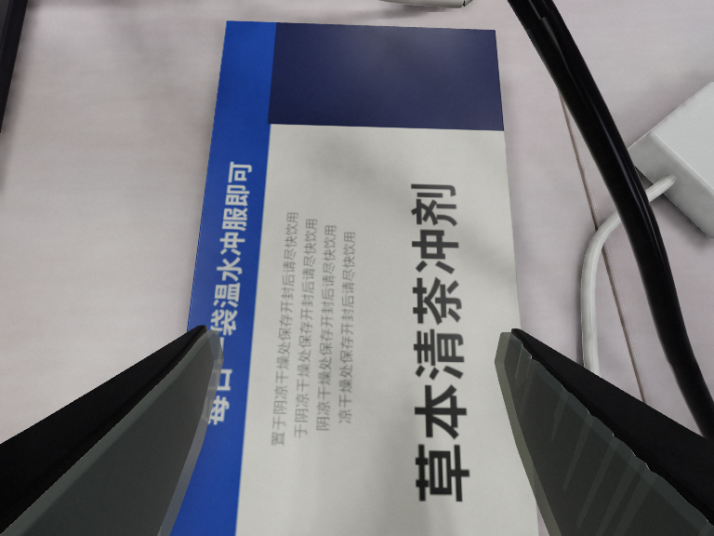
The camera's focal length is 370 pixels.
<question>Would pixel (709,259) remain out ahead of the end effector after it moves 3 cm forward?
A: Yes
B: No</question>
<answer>A</answer>
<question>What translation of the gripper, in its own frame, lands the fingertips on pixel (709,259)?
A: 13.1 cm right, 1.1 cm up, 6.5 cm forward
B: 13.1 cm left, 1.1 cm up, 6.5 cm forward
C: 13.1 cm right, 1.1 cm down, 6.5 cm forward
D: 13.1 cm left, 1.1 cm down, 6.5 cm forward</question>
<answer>C</answer>
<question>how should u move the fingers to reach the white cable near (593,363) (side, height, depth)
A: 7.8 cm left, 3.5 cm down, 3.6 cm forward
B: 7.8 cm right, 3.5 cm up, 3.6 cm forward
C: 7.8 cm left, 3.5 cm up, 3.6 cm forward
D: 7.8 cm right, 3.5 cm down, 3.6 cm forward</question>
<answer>D</answer>
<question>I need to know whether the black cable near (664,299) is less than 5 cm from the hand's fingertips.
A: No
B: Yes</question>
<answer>A</answer>
